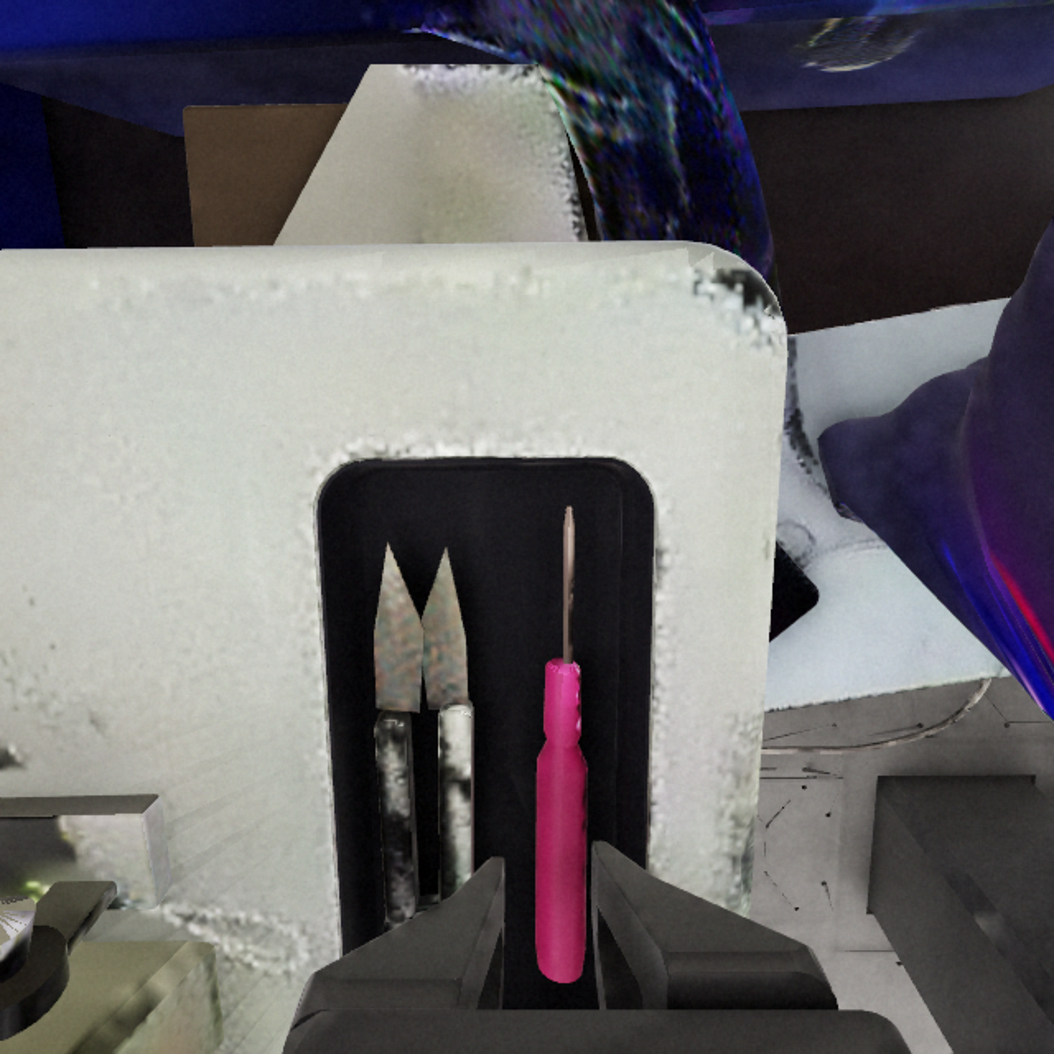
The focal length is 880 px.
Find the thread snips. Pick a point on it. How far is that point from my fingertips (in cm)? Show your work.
Where the fingertips would meet: pixel (548, 878), depth ≈ 18.1 cm
Thread snips: pixel (405, 633), depth ≈ 19.0 cm
Forward = object depth − fingertip depth = 19.0 − 18.1 = 0.9 cm
Right of the fingertips ≈ -3.0 cm
Down from the fingertips ≈ -4.9 cm
Distance = √(forward² + right² + down²) = √(0.9² + (-3.0)² + (-4.9)²) = 5.8 cm
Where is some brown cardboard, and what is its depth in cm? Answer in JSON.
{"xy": [244, 168], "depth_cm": 40.7}
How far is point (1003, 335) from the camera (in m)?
0.259
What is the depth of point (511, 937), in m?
0.215
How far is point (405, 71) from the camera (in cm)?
39.2
